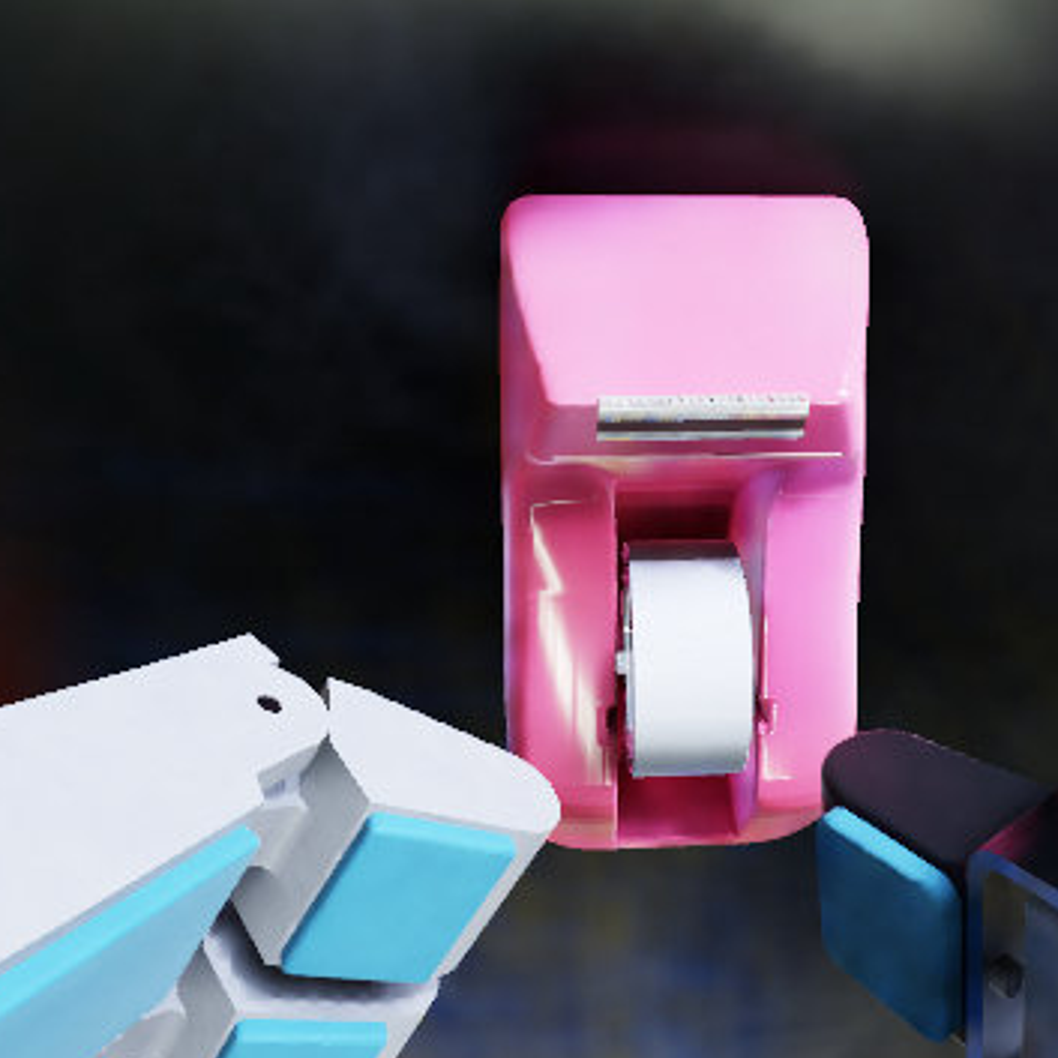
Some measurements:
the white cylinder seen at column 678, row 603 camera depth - 13 centimetres
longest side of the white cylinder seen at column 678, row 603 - 3 centimetres
